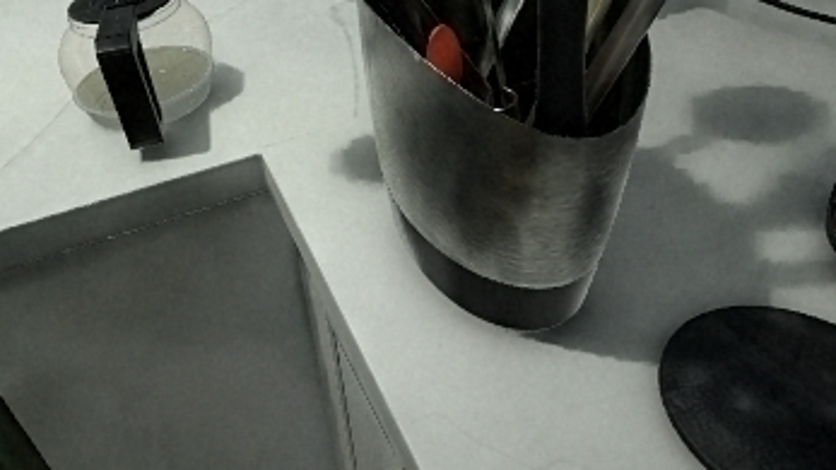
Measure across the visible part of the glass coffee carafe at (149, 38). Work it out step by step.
True size ≈ 12.8 cm
Edge pixels: (80, 108), (187, 1)
Size in pixels = √((187 - 80)² + (108 - 1)²) = 151 px
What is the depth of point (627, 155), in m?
0.267
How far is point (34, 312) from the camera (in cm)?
52.9
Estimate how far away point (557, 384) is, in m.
0.316
